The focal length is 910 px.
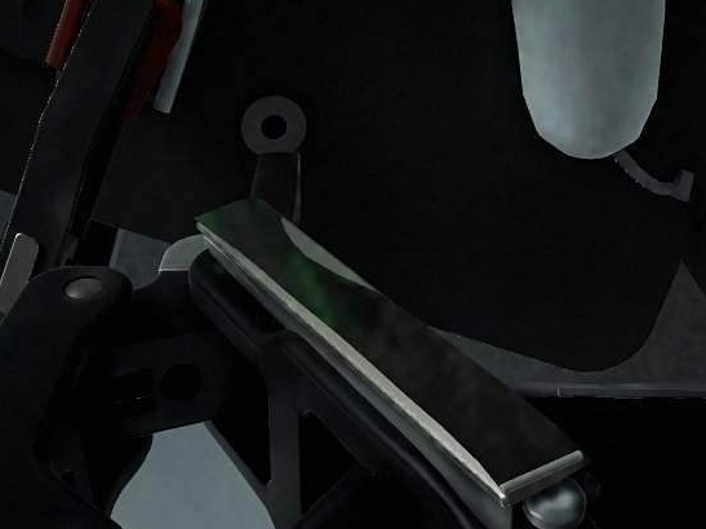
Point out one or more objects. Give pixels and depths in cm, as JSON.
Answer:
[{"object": "grey washer", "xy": [270, 103], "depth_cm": 27.6}]

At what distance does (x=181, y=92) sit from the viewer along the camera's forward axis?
0.909 ft

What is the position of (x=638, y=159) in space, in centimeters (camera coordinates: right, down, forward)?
(9.0, -3.3, 28.8)

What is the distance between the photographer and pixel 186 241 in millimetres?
135

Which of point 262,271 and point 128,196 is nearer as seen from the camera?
point 262,271

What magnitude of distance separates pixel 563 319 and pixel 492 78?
3.23 inches

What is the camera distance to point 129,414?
0.119 m

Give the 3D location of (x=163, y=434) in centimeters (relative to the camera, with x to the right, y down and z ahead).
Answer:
(-7.6, 6.8, 36.3)

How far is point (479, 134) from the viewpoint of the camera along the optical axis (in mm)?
284

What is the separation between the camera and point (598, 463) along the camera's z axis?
0.301ft

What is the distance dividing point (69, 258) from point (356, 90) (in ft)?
0.328

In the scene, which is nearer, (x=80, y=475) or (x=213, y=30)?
(x=80, y=475)

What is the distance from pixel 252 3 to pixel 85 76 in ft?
0.194

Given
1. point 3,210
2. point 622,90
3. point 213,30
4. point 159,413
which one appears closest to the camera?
point 159,413

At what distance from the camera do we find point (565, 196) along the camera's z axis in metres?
0.290

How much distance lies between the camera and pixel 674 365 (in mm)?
1162

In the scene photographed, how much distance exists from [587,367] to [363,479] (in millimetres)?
226

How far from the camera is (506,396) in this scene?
0.083m
